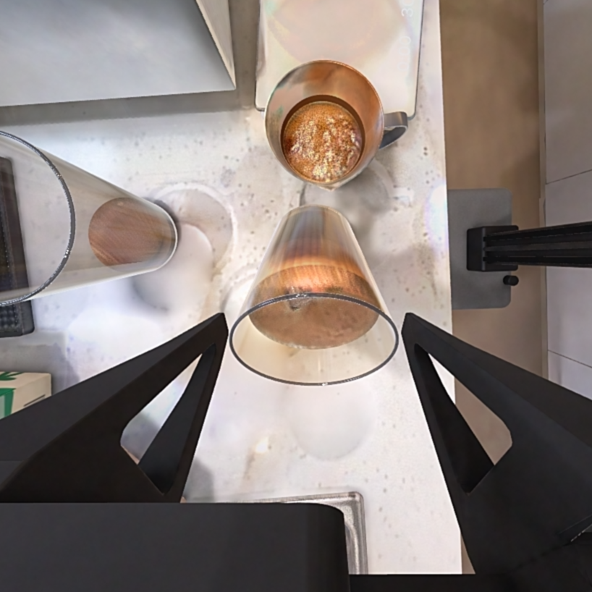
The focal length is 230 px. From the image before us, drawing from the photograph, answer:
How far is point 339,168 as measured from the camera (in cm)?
14.8

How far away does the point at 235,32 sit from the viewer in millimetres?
162

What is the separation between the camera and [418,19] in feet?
0.433

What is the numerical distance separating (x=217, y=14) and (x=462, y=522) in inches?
9.73

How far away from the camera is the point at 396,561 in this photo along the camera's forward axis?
24.0cm

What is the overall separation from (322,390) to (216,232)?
167 mm

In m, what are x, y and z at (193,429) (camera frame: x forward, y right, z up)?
(0.096, -0.037, -0.048)

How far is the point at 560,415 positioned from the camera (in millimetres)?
45

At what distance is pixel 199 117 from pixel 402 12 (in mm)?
173

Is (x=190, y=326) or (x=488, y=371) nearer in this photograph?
(x=488, y=371)

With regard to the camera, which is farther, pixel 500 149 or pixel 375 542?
pixel 500 149

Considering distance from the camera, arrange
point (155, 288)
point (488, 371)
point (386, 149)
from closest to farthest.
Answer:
1. point (488, 371)
2. point (386, 149)
3. point (155, 288)

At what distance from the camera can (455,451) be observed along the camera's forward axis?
8.3cm

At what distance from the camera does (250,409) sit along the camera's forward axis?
0.223 meters

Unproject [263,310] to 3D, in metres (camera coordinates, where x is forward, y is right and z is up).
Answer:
(0.122, -0.016, -0.005)

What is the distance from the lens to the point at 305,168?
15.0cm

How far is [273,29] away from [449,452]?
0.266 m
